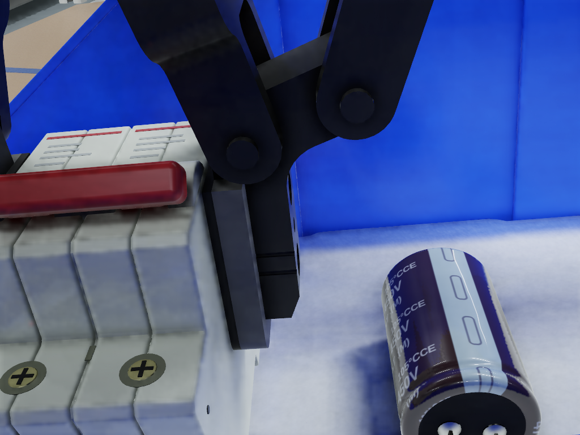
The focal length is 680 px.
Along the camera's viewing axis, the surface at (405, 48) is 10 centimeters out.
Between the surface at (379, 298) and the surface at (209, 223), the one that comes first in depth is the surface at (209, 223).
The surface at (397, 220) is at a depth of 24 centimeters.
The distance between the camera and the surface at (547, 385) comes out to 18 centimeters.
